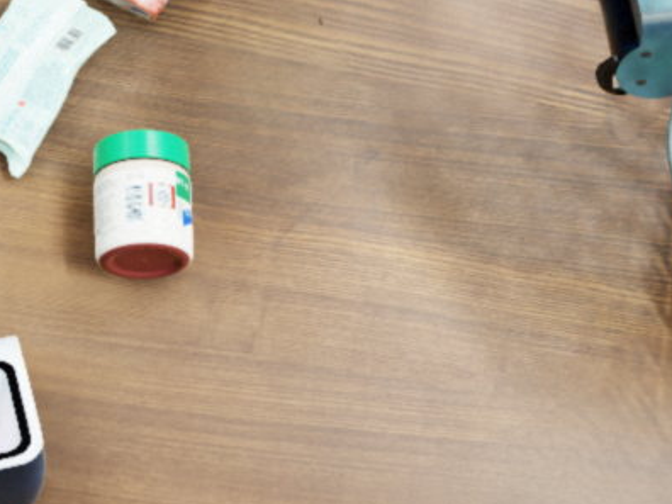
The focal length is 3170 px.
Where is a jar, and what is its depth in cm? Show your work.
Location: (145, 214)
Edge pixels: (141, 159), (145, 278)
Apparent span = sqrt((145 - 141)**2 + (278 - 159)**2) = 119 px
Physical span ~ 8.4 cm
Distance = focal length * physical span / apparent span = 3170 * 8.4 / 119 = 223.8 cm
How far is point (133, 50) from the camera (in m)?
2.22
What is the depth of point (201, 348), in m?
2.14
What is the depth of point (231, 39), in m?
2.23
